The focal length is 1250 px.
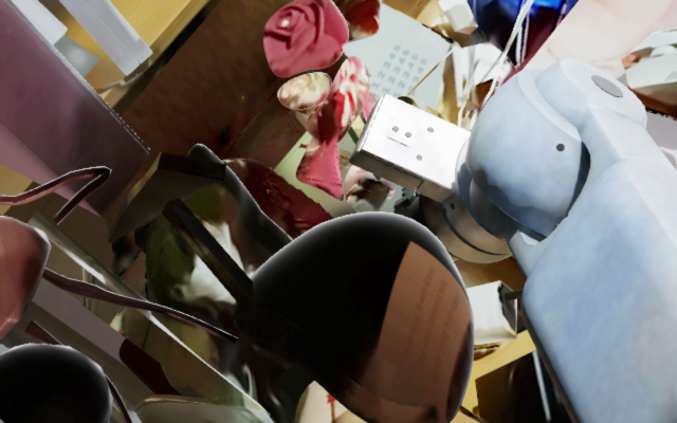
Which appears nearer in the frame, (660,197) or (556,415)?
(660,197)

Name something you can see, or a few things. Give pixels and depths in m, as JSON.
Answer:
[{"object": "artificial flower", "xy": [315, 39], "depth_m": 0.817}]

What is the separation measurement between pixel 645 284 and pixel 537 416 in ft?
1.06

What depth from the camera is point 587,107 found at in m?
0.63

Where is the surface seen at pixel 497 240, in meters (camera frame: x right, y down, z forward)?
(0.090, 0.017, 0.711)

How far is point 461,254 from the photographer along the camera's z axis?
0.75m

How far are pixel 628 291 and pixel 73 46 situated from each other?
1.185 ft

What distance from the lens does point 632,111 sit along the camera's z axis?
0.64 metres

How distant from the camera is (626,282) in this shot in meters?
0.54

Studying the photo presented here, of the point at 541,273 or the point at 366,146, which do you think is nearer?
the point at 541,273

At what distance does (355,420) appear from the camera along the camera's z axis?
823 mm

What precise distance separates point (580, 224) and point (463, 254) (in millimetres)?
172

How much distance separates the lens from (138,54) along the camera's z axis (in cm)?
70.8

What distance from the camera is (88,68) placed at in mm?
728

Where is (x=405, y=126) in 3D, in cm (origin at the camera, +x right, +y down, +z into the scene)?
(3.8, -4.9, 71.3)

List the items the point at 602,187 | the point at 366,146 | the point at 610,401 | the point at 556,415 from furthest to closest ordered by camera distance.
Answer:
the point at 556,415 → the point at 366,146 → the point at 602,187 → the point at 610,401

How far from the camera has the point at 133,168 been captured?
66.6 cm

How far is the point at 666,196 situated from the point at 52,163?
0.30 m
